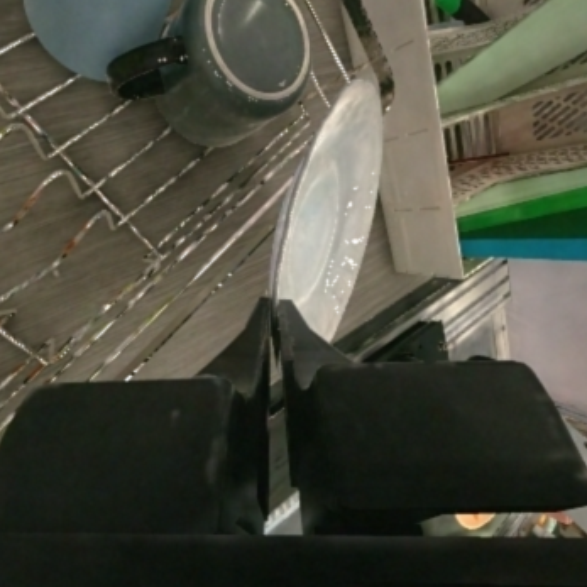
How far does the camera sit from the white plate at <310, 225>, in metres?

0.183 m.

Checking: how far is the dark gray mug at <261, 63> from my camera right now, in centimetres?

20.6 cm.

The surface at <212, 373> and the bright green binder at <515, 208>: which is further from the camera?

The bright green binder at <515, 208>.

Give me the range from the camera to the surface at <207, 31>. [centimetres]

18.3 cm.

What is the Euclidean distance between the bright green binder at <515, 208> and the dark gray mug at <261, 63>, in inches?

10.3 in.

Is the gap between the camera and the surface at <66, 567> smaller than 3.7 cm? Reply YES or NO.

YES.

